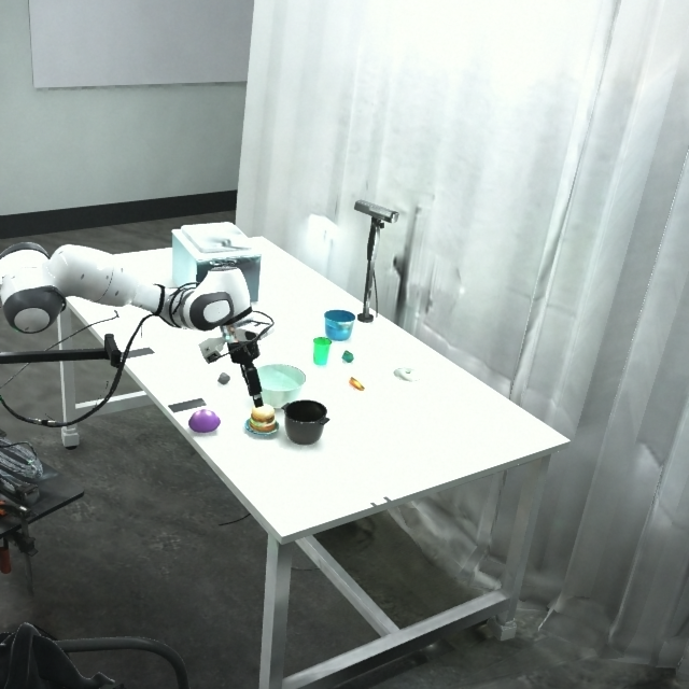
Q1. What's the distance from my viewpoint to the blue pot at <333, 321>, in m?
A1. 2.99

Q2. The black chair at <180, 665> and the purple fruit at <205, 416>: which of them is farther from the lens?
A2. purple fruit

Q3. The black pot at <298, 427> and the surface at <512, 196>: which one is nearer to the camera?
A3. black pot at <298, 427>

